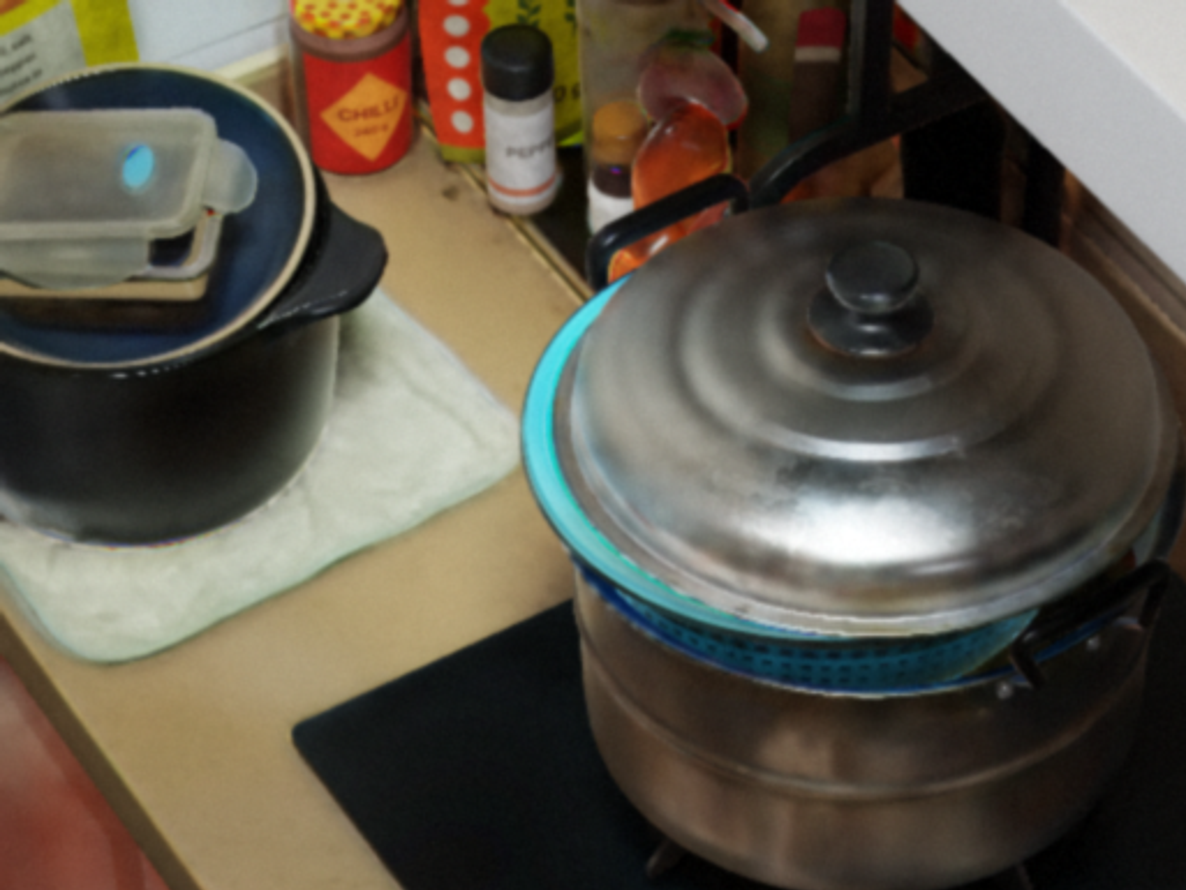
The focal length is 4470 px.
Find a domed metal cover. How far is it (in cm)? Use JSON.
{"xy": [946, 414], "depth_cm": 195.0}
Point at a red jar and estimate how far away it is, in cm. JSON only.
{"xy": [366, 137], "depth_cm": 249.5}
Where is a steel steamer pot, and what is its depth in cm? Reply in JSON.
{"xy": [1016, 731], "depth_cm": 200.1}
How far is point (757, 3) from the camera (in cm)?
239.4
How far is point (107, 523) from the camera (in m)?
2.28
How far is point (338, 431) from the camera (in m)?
2.37
